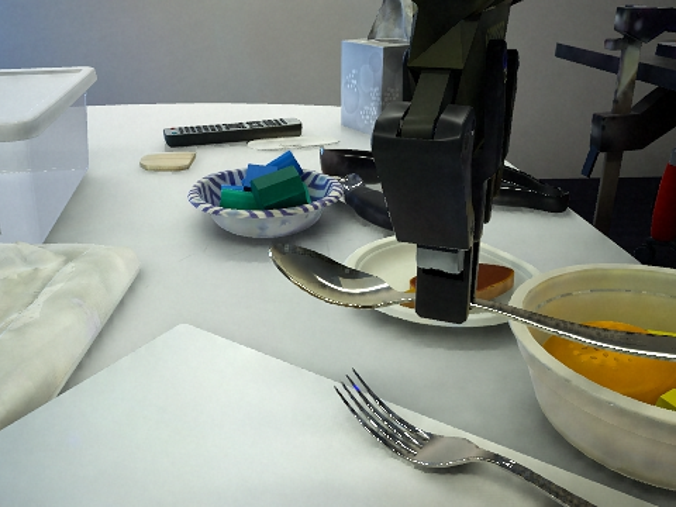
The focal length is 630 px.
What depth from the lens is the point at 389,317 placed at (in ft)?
1.46

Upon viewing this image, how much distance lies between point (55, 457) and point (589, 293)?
0.31m

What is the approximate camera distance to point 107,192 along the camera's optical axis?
27.74 inches

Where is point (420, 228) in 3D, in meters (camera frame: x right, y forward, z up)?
(0.029, 0.220, 0.009)

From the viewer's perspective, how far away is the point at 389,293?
0.936 ft

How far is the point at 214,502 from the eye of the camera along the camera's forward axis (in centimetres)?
26.2

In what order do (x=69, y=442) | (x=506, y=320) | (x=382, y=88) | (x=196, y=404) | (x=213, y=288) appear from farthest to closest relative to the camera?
(x=382, y=88) → (x=213, y=288) → (x=506, y=320) → (x=196, y=404) → (x=69, y=442)

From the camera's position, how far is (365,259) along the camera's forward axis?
1.660ft

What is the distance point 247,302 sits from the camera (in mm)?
466

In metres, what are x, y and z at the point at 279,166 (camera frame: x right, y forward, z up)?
(-0.059, 0.629, 0.087)

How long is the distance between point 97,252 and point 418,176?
355 millimetres

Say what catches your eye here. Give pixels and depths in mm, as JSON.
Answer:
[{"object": "small beige wooden block", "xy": [162, 162], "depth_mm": 790}, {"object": "patterned bowl", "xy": [235, 221], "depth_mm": 558}, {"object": "white bowl", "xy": [586, 414], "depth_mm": 289}, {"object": "silver utensil", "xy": [309, 272], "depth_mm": 295}, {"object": "silver fork", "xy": [447, 452], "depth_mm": 285}]

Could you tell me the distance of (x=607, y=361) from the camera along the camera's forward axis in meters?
0.32

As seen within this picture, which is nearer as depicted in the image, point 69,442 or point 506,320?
point 69,442

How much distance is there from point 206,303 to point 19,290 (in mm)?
129

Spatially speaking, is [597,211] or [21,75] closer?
[597,211]

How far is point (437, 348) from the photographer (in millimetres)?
410

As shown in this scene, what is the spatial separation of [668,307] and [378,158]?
0.885 feet
